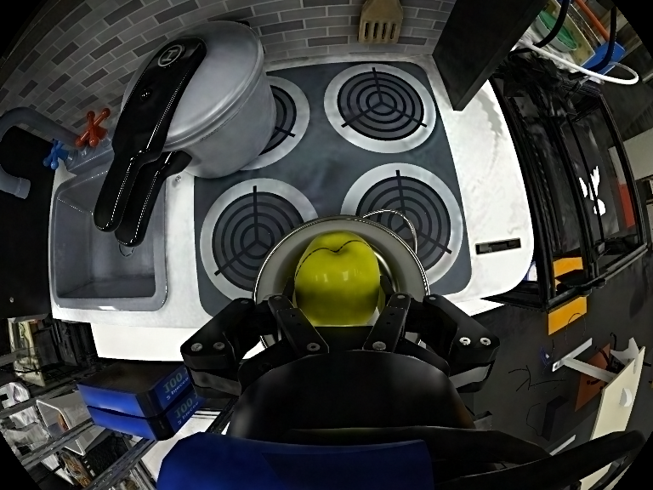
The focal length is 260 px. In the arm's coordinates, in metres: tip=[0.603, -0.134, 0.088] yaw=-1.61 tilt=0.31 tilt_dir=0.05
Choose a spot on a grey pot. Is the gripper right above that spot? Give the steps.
Grey pot: at (221, 156)
Going straight down, the gripper lands at: (336, 284)
Offset right in the image ≈ -0.093 m
Offset up in the image ≈ 0.101 m
Image right, in the arm's axes = (cos(yaw), sin(yaw)) = (cos(-1.61), sin(-1.61)) = (-0.039, -0.999)
Image up, in the arm's axes = (-sin(yaw), cos(yaw)) = (0.999, -0.039)
Move = offset right × image right + offset up × image up = -0.093 × (-0.039, -0.999) + 0.101 × (0.999, -0.039) = (0.105, 0.089) m
Target = tip + move = (0.603, -0.134) + (0.105, 0.089) = (0.708, -0.045) m
Length of the move = √(0.105² + 0.089²) = 0.138 m
Lined up (within 0.02 m)? 0.138 ≥ 0.02, so no
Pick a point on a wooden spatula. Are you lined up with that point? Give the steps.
Wooden spatula: at (388, 12)
Going straight down, the gripper lands at: (336, 284)
Offset right in the image ≈ 0.050 m
Offset up in the image ≈ 0.244 m
Image right, in the arm's axes = (cos(yaw), sin(yaw)) = (cos(-1.61), sin(-1.61)) = (-0.039, -0.999)
Image up, in the arm's axes = (-sin(yaw), cos(yaw)) = (0.999, -0.039)
Move = offset right × image right + offset up × image up = 0.050 × (-0.039, -0.999) + 0.244 × (0.999, -0.039) = (0.242, -0.059) m
Target = tip + move = (0.603, -0.134) + (0.242, -0.059) = (0.845, -0.193) m
Length of the move = √(0.242² + (-0.059)²) = 0.249 m
Lined up (within 0.02 m)? 0.249 ≥ 0.02, so no
